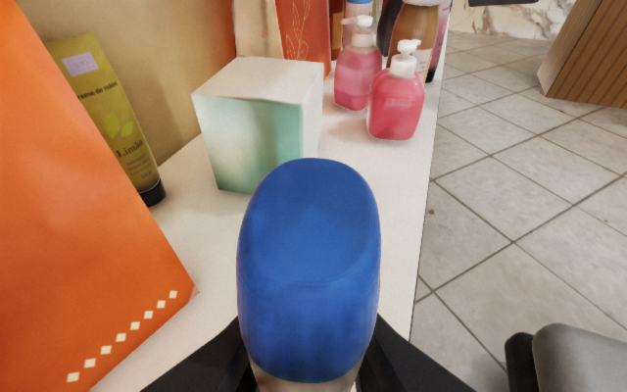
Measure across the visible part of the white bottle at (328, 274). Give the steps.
True size: about 2.9 cm
Endpoints: (236, 274), (379, 274)
Size in pixels = 379 - 236 = 143 px
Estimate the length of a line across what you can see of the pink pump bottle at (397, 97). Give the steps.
True size: about 6.3 cm
Endpoints: (370, 93), (424, 102)
Size in pixels = sqrt((424 - 370)^2 + (102 - 93)^2) = 55 px
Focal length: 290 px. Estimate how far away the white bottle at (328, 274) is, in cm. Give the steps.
Distance from the camera = focal length * true size / size in pixels = 290 * 2.9 / 143 = 5.9 cm
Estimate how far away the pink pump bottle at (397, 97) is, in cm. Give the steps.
Distance from the camera = focal length * true size / size in pixels = 290 * 6.3 / 55 = 33.2 cm
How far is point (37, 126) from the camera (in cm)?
12.1
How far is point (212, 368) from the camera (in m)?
0.06
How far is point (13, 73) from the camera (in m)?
0.11
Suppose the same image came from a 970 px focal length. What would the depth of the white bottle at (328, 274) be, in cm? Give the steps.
Distance from the camera = focal length * true size / size in pixels = 970 * 2.9 / 143 = 19.7 cm
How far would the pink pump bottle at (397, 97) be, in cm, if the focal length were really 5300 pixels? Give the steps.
Distance from the camera = focal length * true size / size in pixels = 5300 * 6.3 / 55 = 607.1 cm
